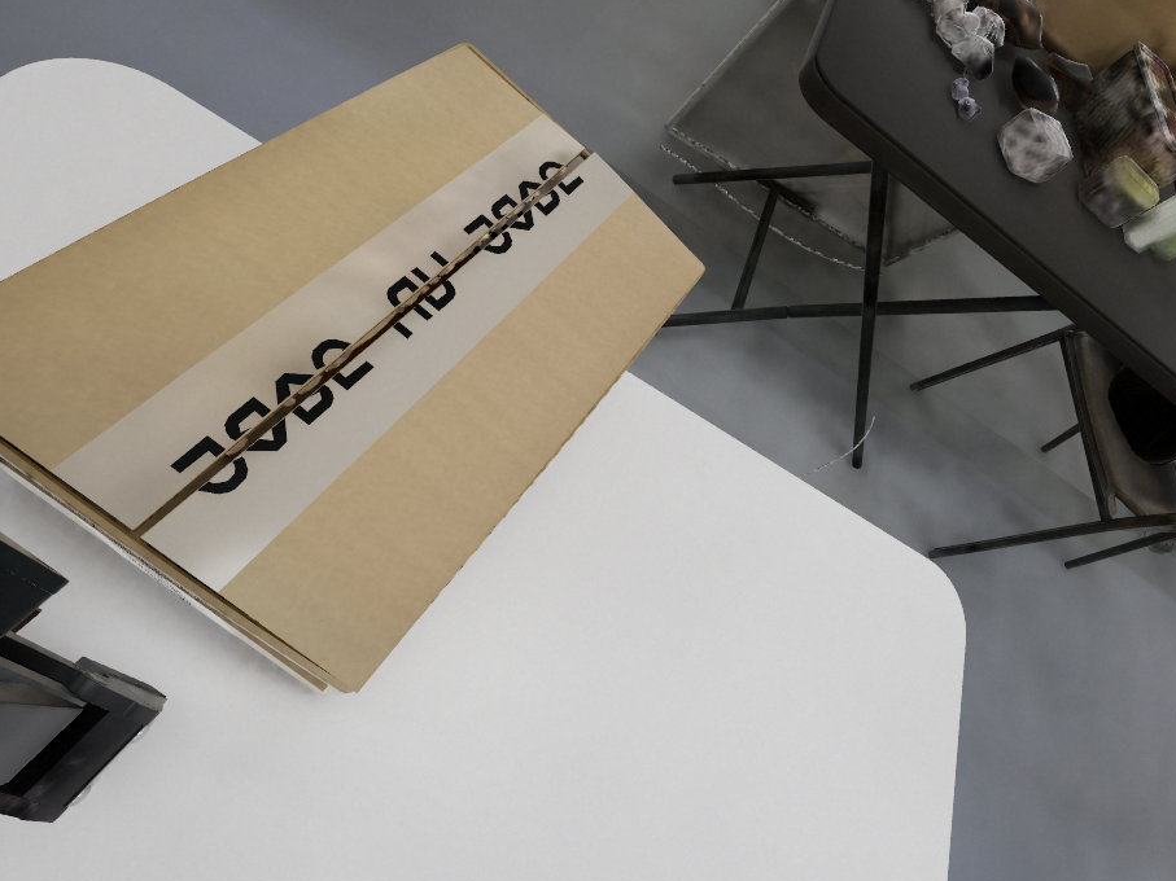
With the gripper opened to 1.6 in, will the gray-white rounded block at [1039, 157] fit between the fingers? no
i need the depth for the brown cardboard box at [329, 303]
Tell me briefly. The estimated depth of the brown cardboard box at [329, 303] from the camera is 8.1 in.
